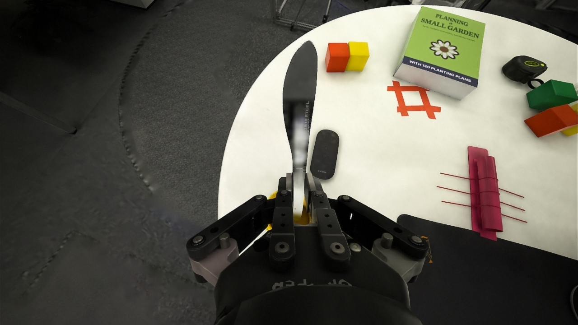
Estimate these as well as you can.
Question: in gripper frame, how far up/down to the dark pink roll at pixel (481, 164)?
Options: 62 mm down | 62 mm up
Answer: 62 mm down

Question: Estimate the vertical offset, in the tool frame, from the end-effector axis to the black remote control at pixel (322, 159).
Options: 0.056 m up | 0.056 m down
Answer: 0.056 m down

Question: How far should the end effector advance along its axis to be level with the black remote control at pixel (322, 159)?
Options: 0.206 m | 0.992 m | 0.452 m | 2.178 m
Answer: 0.206 m

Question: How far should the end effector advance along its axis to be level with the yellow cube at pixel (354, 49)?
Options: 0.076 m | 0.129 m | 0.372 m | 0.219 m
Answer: 0.372 m

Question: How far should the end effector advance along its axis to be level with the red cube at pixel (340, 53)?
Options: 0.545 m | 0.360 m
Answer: 0.360 m

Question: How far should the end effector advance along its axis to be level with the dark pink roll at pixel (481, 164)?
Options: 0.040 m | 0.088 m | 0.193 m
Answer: 0.193 m

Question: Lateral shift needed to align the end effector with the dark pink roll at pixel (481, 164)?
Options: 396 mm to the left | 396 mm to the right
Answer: 396 mm to the right

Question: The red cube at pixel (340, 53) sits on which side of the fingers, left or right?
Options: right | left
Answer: right

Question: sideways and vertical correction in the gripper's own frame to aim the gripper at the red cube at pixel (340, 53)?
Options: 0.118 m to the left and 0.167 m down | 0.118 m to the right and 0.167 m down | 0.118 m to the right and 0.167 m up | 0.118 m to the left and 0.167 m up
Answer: 0.118 m to the right and 0.167 m up

